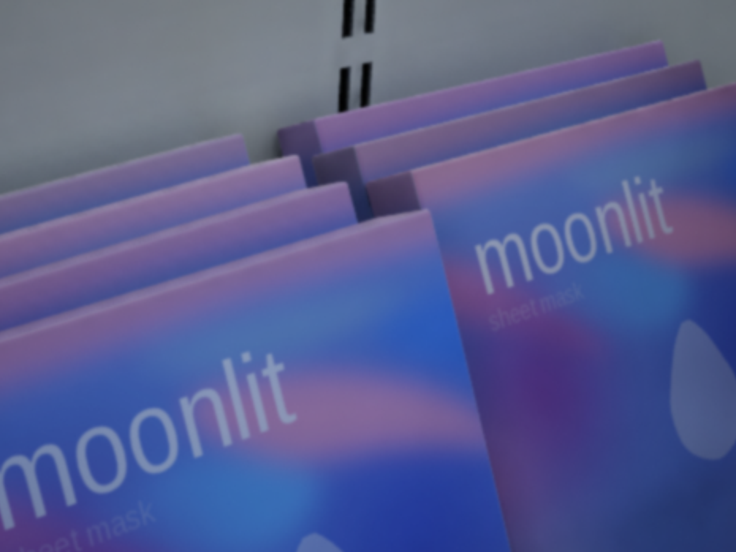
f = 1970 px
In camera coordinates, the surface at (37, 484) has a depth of 38.4 cm.
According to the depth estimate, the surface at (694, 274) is 55.2 cm from the camera.
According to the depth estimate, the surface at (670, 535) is 53.1 cm from the camera.
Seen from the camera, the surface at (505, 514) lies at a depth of 49.5 cm.
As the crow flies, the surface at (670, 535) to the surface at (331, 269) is 14.8 cm.
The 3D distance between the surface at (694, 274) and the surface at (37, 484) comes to 23.3 cm.
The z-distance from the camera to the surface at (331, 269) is 43.8 cm.
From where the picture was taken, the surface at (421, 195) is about 49.0 cm away.
